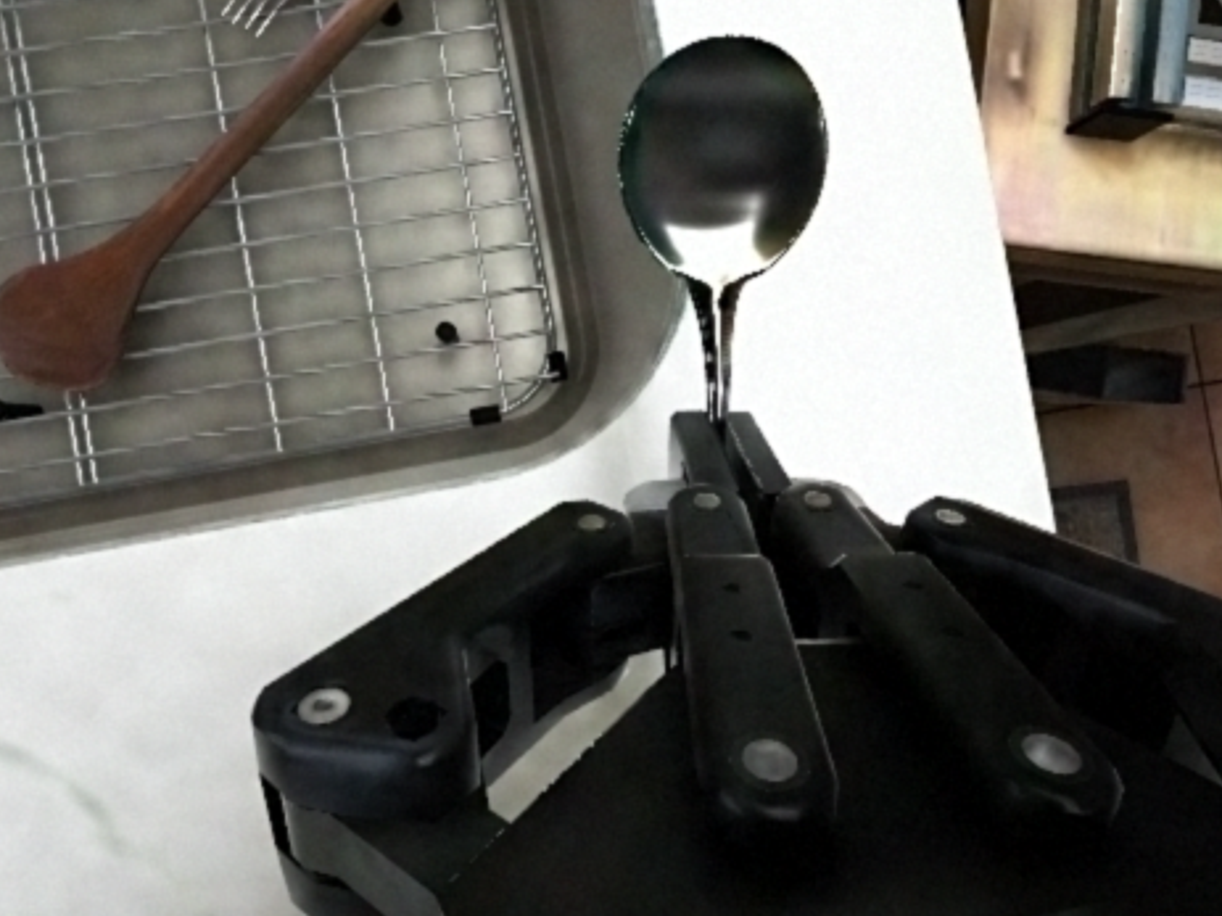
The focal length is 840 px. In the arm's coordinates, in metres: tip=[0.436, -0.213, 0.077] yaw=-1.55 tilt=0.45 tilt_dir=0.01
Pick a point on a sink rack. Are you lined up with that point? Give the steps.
Sink rack: at (6, 413)
Spot straight below the gripper: (667, 456)
Offset right in the picture ≈ -0.316 m
Offset up in the picture ≈ 0.030 m
Picture right, in the arm's axes = (cos(yaw), sin(yaw)) = (cos(-1.55), sin(-1.55)) = (0.021, -1.000)
Picture up, in the arm's axes = (-sin(yaw), cos(yaw)) = (1.000, 0.021)
Move = offset right × picture right + offset up × picture up = -0.316 × (0.021, -1.000) + 0.030 × (1.000, 0.021) = (0.023, 0.317) m
Goal = tip + move = (0.436, -0.213) + (0.023, 0.317) = (0.459, 0.104) m
Distance to move = √(0.023² + 0.317²) = 0.318 m
Lined up (within 0.02 m)? 0.318 ≥ 0.02, so no
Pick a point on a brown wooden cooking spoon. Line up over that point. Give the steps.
Brown wooden cooking spoon: at (83, 326)
Spot straight below the gripper: (667, 456)
Offset right in the picture ≈ -0.272 m
Offset up in the picture ≈ 0.073 m
Picture right, in the arm's axes = (cos(yaw), sin(yaw)) = (cos(-1.55), sin(-1.55)) = (0.021, -1.000)
Picture up, in the arm's axes = (-sin(yaw), cos(yaw)) = (1.000, 0.021)
Move = offset right × picture right + offset up × picture up = -0.272 × (0.021, -1.000) + 0.073 × (1.000, 0.021) = (0.067, 0.274) m
Goal = tip + move = (0.436, -0.213) + (0.067, 0.274) = (0.503, 0.061) m
Distance to move = √(0.067² + 0.274²) = 0.282 m
Already lined up (within 0.02 m)? 0.282 ≥ 0.02, so no
